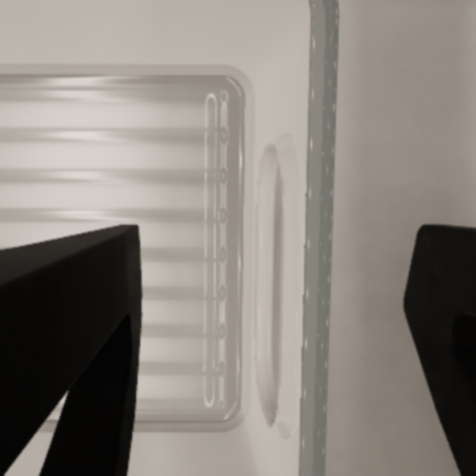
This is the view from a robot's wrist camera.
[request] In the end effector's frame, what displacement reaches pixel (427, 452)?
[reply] 5.2 cm right; 7.9 cm down; 3.6 cm forward
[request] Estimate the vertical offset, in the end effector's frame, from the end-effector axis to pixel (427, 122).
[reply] 0.5 cm up
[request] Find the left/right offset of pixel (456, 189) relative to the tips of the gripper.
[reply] 5.6 cm right
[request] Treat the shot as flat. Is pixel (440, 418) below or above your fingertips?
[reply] below
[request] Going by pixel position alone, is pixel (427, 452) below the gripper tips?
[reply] yes
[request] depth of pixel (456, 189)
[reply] 14.0 cm
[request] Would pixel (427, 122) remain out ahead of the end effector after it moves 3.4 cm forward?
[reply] yes
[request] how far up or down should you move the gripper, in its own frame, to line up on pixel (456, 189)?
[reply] 1.1 cm down
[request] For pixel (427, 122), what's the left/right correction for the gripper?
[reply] 4.8 cm right
